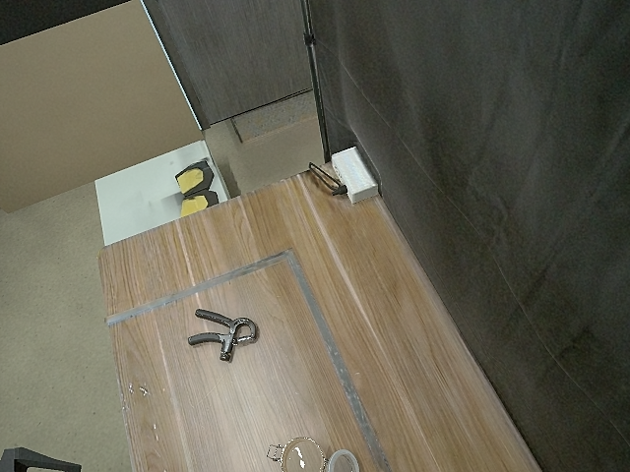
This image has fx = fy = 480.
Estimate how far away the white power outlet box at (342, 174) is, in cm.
129.5
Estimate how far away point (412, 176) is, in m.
0.94
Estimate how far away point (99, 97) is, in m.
2.14
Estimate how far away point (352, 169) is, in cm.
121.3
